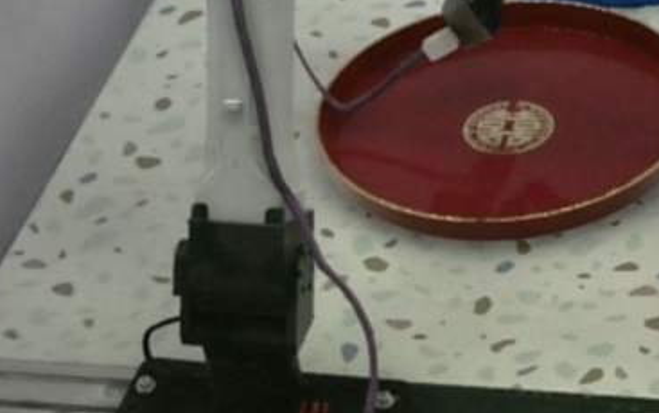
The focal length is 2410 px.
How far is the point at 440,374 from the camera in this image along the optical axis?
1.674m

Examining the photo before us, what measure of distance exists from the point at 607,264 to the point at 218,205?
1.073ft

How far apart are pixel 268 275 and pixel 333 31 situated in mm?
524

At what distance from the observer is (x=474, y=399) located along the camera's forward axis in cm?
164.4

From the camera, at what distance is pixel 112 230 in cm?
186.4

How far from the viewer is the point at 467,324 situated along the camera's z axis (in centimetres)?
171.4

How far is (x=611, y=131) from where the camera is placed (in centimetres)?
186.9

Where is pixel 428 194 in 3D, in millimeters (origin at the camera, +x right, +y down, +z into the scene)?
(75, -9, 1836)

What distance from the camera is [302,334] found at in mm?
1592

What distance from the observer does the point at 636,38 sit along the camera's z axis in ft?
6.410

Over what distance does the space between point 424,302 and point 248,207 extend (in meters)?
0.222

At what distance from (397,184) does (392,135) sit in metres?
0.066

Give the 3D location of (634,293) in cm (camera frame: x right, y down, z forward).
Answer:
(21.8, 6.2, 171.5)

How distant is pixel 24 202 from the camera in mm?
1969

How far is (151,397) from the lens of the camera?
1672mm

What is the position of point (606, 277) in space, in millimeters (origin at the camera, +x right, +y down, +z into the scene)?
(200, 51, 1735)
